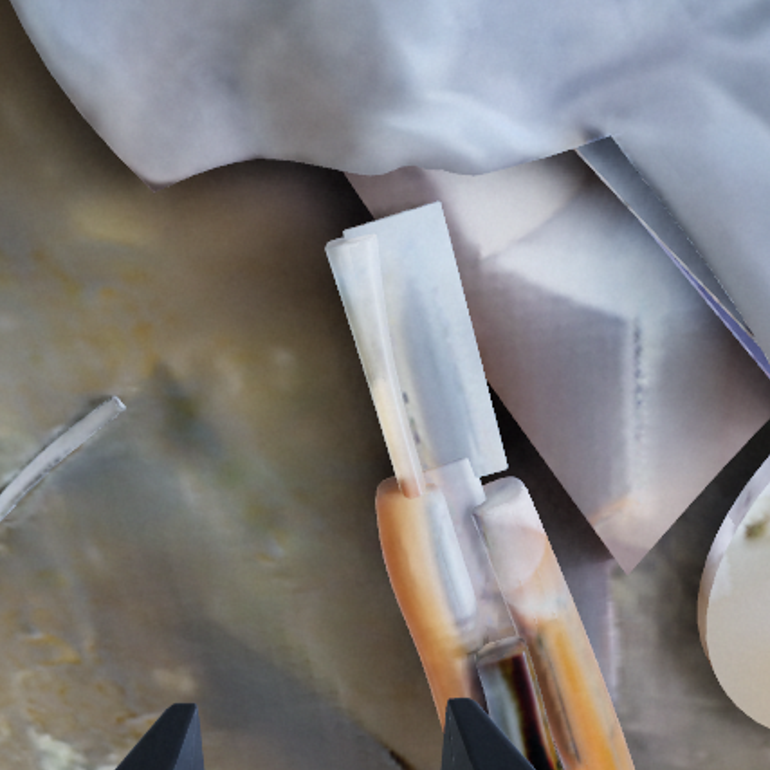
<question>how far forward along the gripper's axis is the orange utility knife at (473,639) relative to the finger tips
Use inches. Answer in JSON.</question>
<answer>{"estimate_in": 1.9}</answer>
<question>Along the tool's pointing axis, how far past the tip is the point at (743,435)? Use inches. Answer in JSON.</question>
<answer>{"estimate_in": 2.3}</answer>
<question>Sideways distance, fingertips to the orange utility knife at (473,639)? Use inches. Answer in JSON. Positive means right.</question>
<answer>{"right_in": 1.0}</answer>
